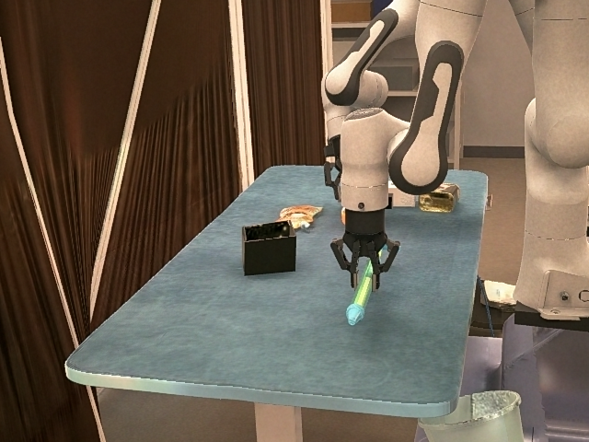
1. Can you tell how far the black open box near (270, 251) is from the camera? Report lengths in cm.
176 centimeters
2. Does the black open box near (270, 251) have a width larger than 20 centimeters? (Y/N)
N
